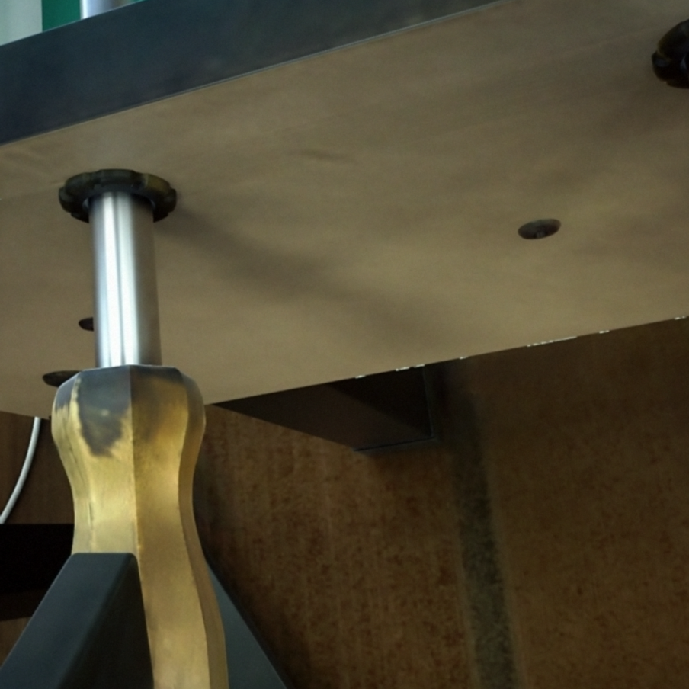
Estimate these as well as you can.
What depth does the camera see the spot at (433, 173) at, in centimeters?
22.0 cm

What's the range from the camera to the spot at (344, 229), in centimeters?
25.0 cm

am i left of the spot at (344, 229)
no

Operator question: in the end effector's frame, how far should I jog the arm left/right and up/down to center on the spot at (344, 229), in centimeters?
2.3 cm left / 1.4 cm up

